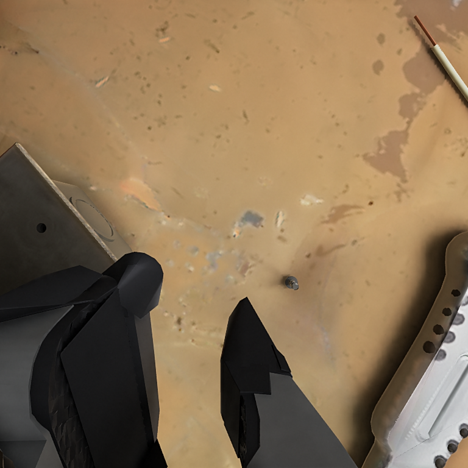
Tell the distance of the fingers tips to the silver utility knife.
13.7 cm
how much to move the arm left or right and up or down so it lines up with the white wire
11.4 cm to the right and 7.3 cm up
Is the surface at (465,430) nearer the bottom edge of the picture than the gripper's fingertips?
yes
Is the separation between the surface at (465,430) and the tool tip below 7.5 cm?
no
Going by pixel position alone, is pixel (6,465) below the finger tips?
yes
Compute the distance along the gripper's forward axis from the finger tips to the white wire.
11.7 cm
